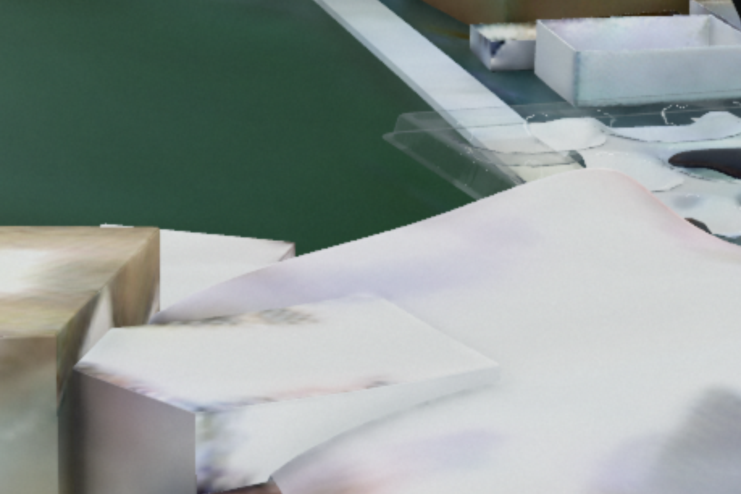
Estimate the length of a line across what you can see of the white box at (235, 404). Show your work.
True size ≈ 15.0 cm
Endpoints: (74, 426), (500, 369)
Size in the image = sqrt((500 - 74)^2 + (426 - 369)^2) = 430 px
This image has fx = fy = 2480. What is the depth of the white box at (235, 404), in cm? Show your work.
Distance from the camera = focal length * true size / size in the image = 2480 * 15.0 / 430 = 86.5 cm
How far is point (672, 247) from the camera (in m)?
1.011
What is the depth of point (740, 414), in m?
0.870
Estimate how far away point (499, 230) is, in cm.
100.5
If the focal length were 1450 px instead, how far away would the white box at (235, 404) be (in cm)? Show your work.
Distance from the camera = focal length * true size / size in the image = 1450 * 15.0 / 430 = 50.6 cm
